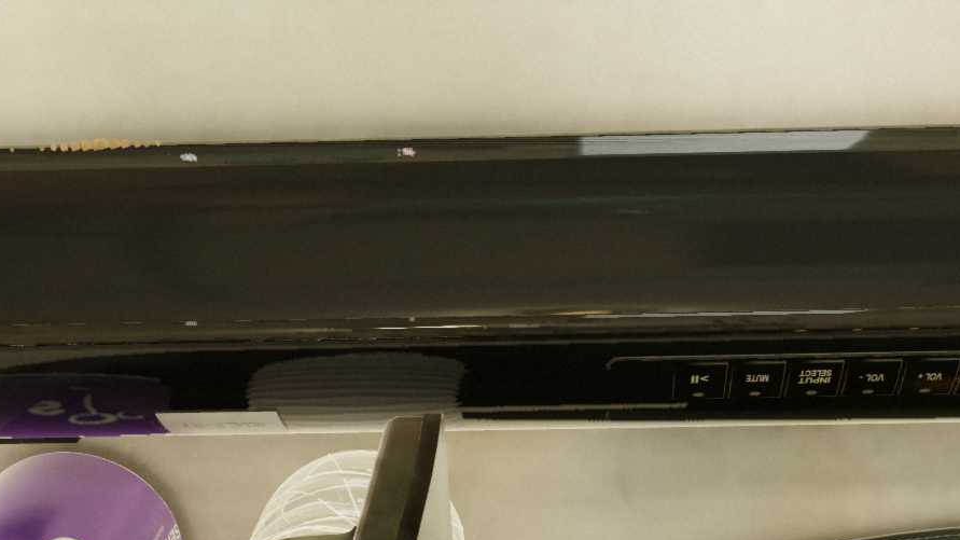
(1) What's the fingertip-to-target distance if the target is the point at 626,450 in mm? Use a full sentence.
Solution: The straight-line distance between the gripper tips and the point at 626,450 is 215 mm.
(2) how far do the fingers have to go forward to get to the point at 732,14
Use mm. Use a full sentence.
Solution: The gripper's remaining advance to be level with the point at 732,14 is 194 mm.
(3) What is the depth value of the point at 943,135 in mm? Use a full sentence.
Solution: By my estimate, the point at 943,135 is 308 mm from the camera.
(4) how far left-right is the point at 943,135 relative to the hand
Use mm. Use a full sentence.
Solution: In the left-right direction, the point at 943,135 is displaced from the claw by 66 mm right.
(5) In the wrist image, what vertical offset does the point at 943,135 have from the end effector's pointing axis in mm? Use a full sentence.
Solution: Viewed through the wrist-mounted camera, the point at 943,135 is displaced vertically from the gripper's boresight by 11 mm up.
